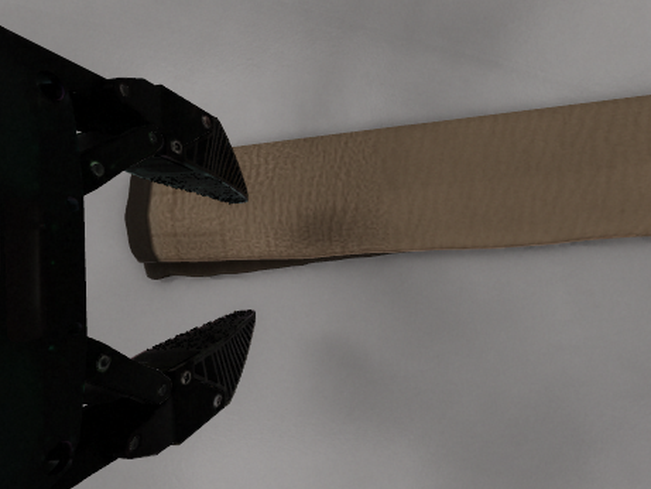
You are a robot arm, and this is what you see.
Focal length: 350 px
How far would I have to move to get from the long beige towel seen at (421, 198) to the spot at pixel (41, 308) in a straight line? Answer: approx. 0.183 m
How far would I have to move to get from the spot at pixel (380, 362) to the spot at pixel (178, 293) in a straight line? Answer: approx. 0.152 m
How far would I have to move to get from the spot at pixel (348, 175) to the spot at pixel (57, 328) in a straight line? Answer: approx. 0.175 m
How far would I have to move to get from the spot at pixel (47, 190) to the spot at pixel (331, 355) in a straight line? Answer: approx. 0.196 m
